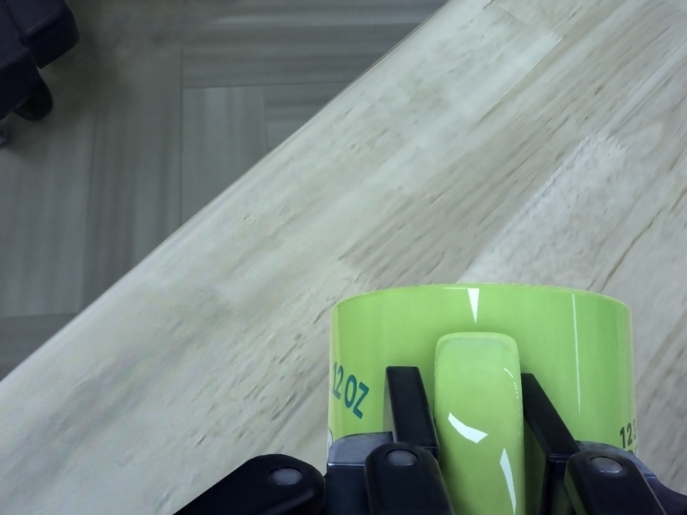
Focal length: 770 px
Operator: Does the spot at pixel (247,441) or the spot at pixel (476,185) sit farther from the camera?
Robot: spot at pixel (476,185)
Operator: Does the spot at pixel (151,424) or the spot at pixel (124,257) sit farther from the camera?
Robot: spot at pixel (124,257)
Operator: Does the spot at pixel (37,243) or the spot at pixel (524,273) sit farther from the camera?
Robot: spot at pixel (37,243)
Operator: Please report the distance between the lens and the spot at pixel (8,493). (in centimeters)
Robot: 31.3
